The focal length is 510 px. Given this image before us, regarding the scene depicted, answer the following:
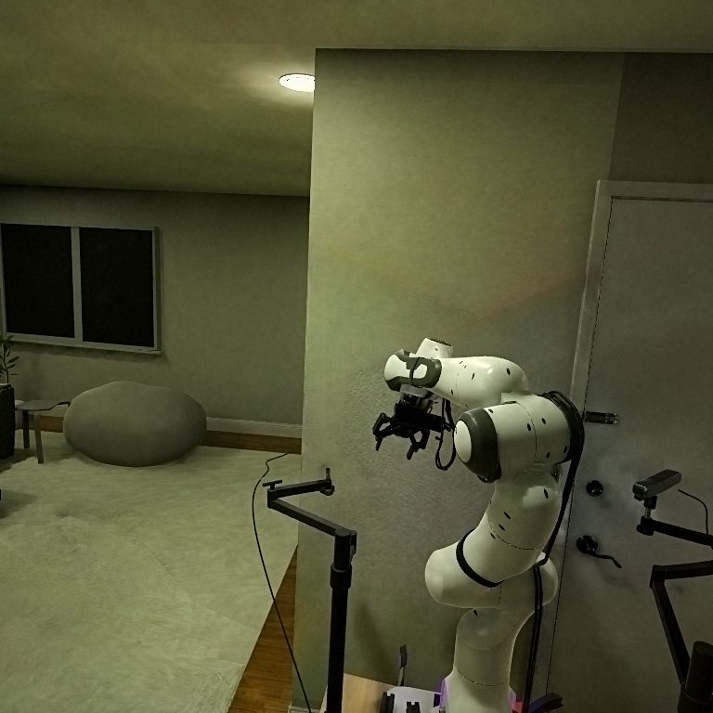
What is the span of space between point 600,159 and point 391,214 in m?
0.633

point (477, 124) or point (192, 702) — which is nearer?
point (477, 124)

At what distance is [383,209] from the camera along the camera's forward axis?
1599mm

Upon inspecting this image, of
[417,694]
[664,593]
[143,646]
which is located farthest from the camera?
[143,646]

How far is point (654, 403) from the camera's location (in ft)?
5.278

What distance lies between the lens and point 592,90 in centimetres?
148.1

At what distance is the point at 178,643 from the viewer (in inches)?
94.52

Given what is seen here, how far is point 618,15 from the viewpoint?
1257 millimetres

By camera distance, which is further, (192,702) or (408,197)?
(192,702)

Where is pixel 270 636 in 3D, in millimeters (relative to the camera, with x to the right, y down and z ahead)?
(-419, 1365, 2493)

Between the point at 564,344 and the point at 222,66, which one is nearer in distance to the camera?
the point at 564,344

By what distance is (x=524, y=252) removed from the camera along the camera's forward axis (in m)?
1.576

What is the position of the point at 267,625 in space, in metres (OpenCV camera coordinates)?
(-0.446, 1.351, 2.568)

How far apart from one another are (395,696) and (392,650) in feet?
2.394

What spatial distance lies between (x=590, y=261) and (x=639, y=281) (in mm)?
163

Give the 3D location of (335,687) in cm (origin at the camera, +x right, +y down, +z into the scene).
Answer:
(-4.3, 68.6, 105.9)

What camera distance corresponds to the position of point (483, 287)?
1.606 metres

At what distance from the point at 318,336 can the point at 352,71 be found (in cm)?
81.4

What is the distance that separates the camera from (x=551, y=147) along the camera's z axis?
4.980 feet

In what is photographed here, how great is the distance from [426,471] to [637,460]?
0.674 meters

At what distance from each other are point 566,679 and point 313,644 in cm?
90.6

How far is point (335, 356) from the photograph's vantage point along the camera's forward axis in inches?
66.74

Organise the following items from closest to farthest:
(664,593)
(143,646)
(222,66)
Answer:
1. (664,593)
2. (222,66)
3. (143,646)
